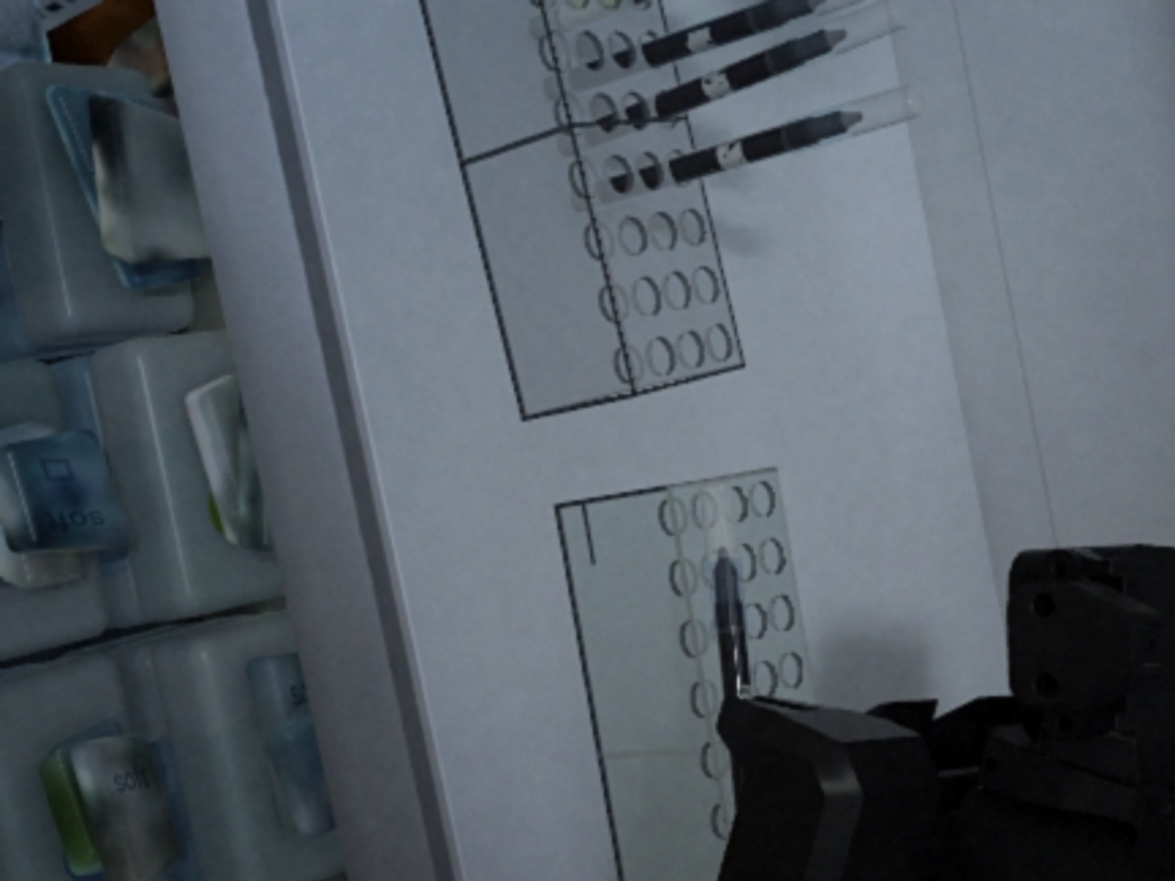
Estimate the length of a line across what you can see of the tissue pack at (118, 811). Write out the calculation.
Actual size ≈ 4.0 cm
Edges: (89, 820), (165, 799)
Size in the image = sqrt((165 - 89)^2 + (820 - 799)^2) = 79 px
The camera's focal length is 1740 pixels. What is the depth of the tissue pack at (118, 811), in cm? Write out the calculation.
Distance from the camera = focal length * actual size / size in the image = 1740 * 4.0 / 79 = 88.1 cm
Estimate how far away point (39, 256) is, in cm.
99.4
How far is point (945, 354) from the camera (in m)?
0.763
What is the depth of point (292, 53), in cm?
49.3
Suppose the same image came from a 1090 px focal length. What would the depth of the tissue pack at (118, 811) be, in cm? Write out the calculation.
Distance from the camera = focal length * actual size / size in the image = 1090 * 4.0 / 79 = 55.2 cm
